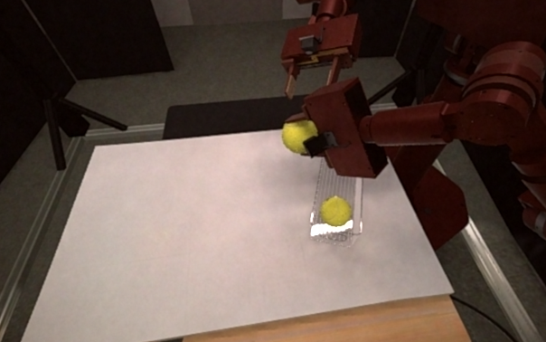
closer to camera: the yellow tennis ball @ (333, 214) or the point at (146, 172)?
The yellow tennis ball @ (333, 214).
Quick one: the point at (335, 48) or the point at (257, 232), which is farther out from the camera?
My answer is the point at (257, 232).
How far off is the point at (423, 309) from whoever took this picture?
Somewhere near 52.6 cm.
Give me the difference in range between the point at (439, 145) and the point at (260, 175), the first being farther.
Roughly 18.8 cm.
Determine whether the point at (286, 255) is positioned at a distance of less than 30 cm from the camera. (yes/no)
No.
